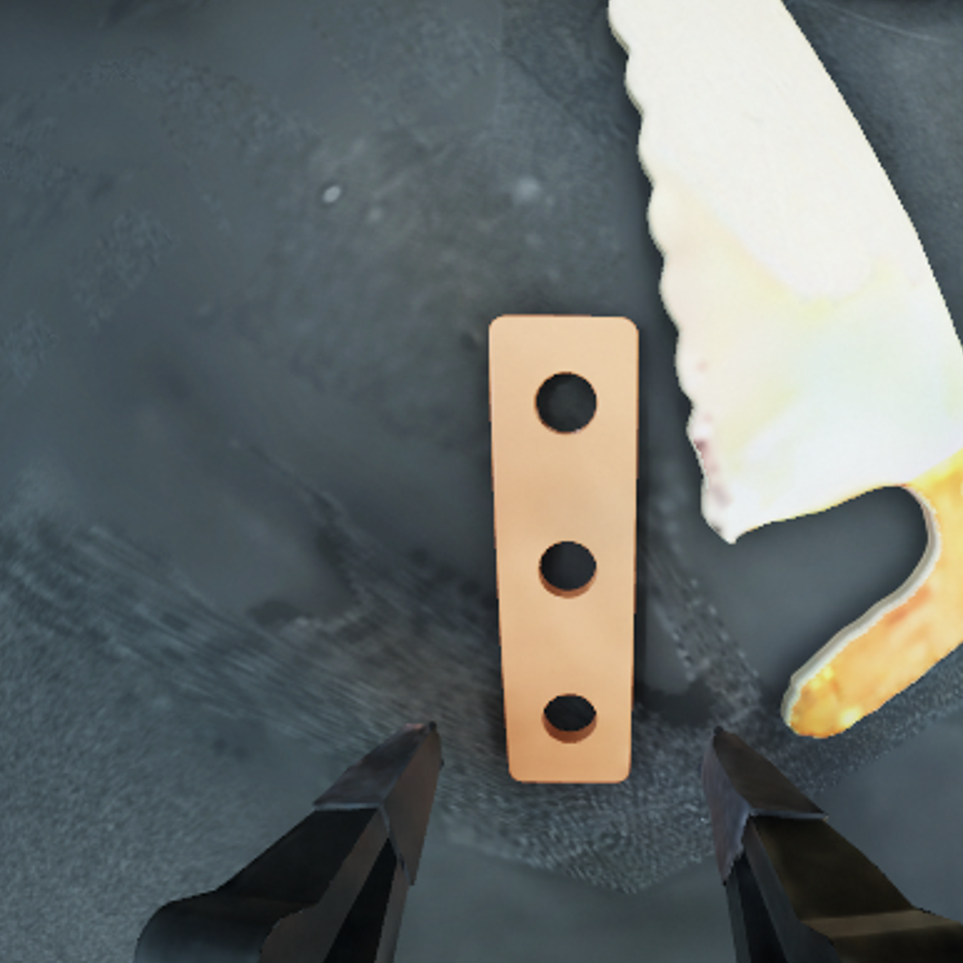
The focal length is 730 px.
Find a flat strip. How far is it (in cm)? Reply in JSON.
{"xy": [545, 505], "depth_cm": 15.4}
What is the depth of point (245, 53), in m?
0.127
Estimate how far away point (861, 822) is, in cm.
18.6
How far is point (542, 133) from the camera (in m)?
0.136
